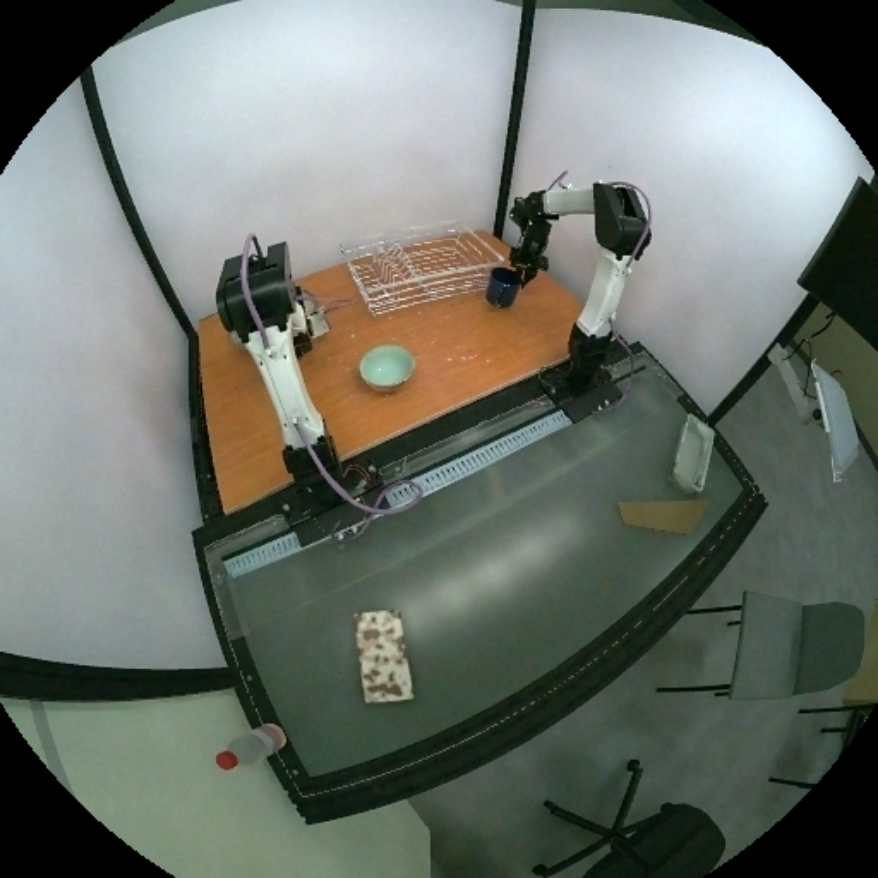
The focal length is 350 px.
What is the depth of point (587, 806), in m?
0.741
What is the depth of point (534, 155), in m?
0.880
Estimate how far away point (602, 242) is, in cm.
50.7
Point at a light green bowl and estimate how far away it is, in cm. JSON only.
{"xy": [383, 369], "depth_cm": 78.0}
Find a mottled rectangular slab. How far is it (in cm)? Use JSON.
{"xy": [378, 679], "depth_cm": 45.9}
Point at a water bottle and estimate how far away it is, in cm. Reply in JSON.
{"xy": [246, 745], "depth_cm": 29.7}
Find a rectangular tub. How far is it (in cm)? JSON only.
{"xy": [695, 448], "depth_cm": 71.5}
